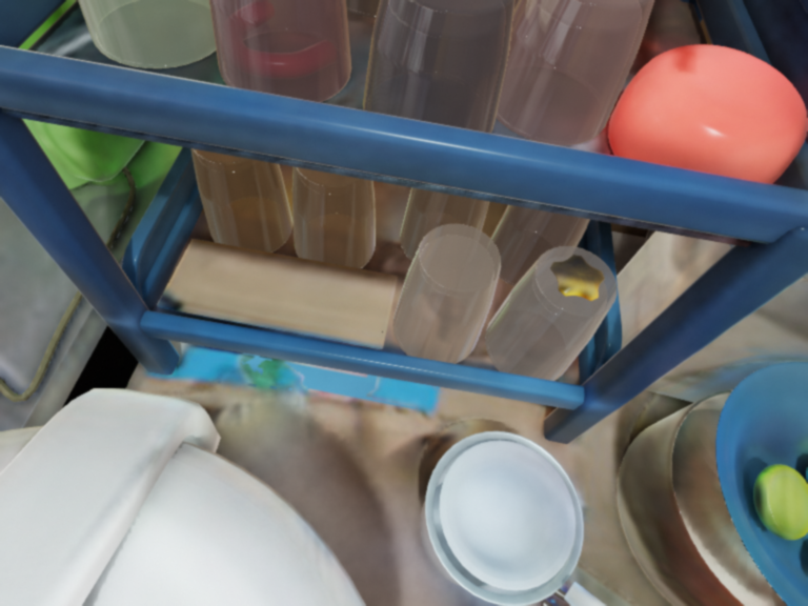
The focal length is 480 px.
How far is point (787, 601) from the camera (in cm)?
27.1
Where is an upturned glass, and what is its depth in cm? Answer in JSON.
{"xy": [459, 283], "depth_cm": 30.3}
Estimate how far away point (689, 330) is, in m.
0.258
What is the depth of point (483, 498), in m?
0.332
